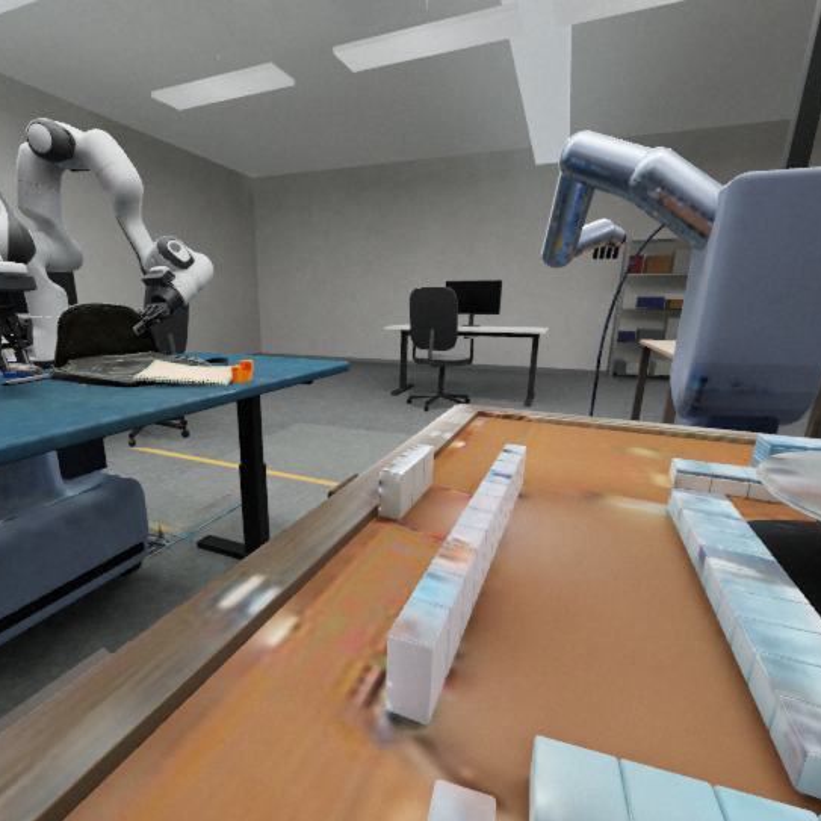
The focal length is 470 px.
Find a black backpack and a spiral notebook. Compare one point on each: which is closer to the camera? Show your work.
Black backpack: pixel (103, 353), depth: about 125.9 cm
Spiral notebook: pixel (156, 374), depth: about 110.8 cm
Compare the depths: 110.8 < 125.9
Closer to the camera: spiral notebook
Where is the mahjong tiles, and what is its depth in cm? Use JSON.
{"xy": [753, 599], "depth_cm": 29.4}
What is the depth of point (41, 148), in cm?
125.5
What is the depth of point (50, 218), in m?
1.402
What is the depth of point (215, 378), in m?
1.116
